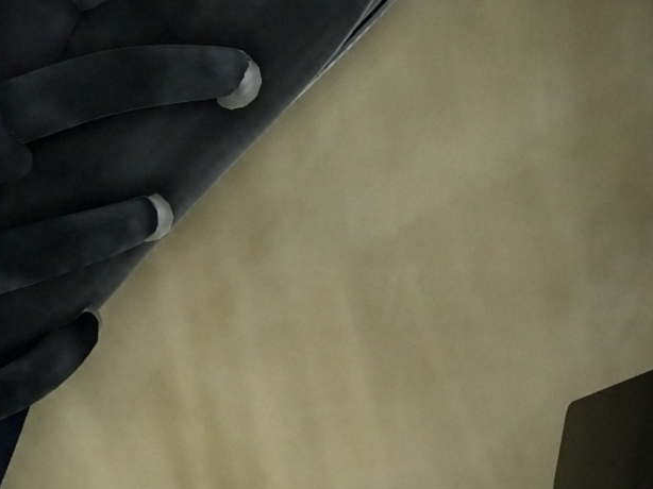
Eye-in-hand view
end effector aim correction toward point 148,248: 6 mm to the left, 14 mm up
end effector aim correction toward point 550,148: 56 mm to the right, 11 mm up
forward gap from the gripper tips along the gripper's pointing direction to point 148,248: 17 mm
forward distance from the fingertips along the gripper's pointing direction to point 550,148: 67 mm
